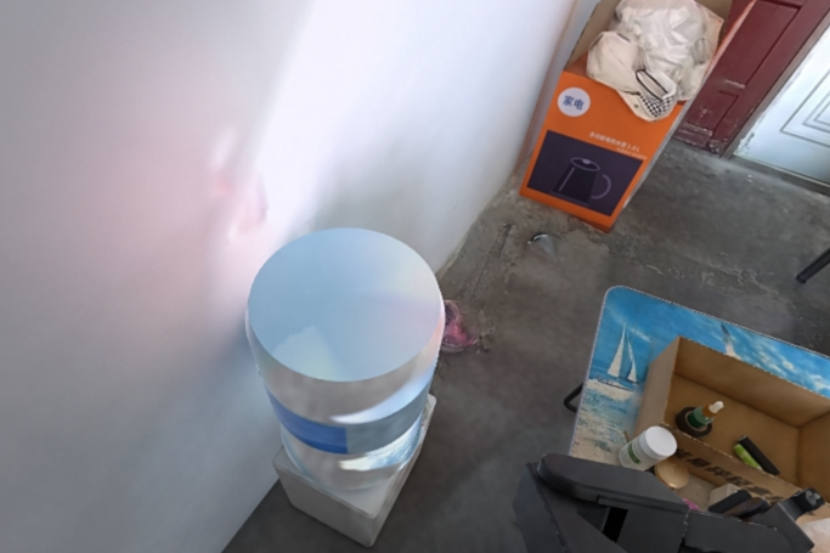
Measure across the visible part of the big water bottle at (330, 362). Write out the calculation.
Physical size ≈ 25.1 cm
Opposite edges: (263, 385), (444, 325)
Size in pixels = √((444 - 263)² + (385 - 325)²) = 191 px
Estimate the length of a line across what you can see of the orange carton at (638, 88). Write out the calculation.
Physical size ≈ 42.7 cm
Opposite edges: (573, 48), (682, 116)
Size in pixels = √((682 - 573)² + (116 - 48)²) = 128 px
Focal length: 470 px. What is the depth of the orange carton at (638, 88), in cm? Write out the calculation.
Depth = focal length × physical size / size in pixels = 470 × 42.7 / 128 = 156.8 cm
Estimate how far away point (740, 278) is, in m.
1.748
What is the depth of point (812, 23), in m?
1.693
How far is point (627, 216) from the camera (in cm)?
190.5
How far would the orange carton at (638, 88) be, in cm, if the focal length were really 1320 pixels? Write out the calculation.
Depth = focal length × physical size / size in pixels = 1320 × 42.7 / 128 = 440.3 cm
